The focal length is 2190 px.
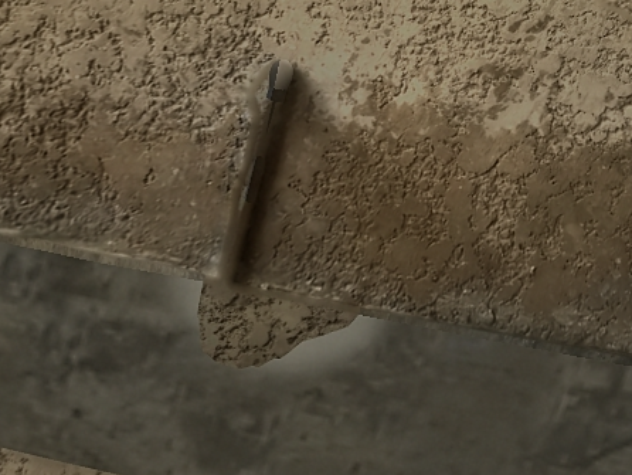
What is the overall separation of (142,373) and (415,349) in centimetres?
28.6

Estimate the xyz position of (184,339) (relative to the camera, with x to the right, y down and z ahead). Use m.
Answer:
(-0.136, 0.106, 2.277)

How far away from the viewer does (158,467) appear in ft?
7.64

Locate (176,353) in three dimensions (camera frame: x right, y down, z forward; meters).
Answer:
(-0.145, 0.121, 2.282)

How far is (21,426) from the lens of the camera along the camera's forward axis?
2306mm

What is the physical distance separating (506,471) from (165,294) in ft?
1.36

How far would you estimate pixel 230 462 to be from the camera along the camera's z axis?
2330 mm

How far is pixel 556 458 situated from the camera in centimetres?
234.2

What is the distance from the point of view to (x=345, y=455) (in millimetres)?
2332

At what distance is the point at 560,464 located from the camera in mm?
2345

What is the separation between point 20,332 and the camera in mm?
2266

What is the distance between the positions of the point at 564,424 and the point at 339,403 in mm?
240

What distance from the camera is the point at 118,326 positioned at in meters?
2.27

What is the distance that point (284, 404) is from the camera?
2.31m

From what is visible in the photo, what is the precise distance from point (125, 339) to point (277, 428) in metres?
0.19

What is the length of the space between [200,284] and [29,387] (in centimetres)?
21.4

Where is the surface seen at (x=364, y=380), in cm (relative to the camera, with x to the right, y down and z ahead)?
(5.1, 15.0, 230.1)

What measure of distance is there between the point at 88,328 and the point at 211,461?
0.656 feet
